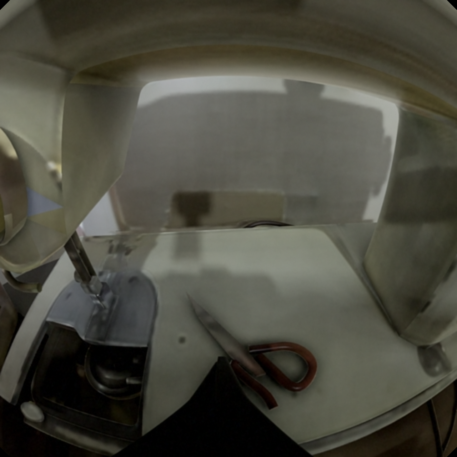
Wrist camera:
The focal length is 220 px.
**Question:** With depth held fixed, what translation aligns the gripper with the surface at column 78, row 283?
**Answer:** left 11.3 cm, then up 0.7 cm

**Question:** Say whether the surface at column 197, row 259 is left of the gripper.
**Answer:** yes

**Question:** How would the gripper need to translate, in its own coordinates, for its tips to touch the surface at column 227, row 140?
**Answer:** right 0.2 cm, then up 14.2 cm, then forward 19.9 cm

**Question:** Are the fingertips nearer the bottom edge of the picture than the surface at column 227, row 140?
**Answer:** yes

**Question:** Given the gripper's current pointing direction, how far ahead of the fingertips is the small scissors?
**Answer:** roughly 2.8 cm

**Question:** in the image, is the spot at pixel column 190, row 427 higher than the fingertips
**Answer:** no

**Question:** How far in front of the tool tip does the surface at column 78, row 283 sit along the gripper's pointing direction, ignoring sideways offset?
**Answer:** roughly 6.2 cm

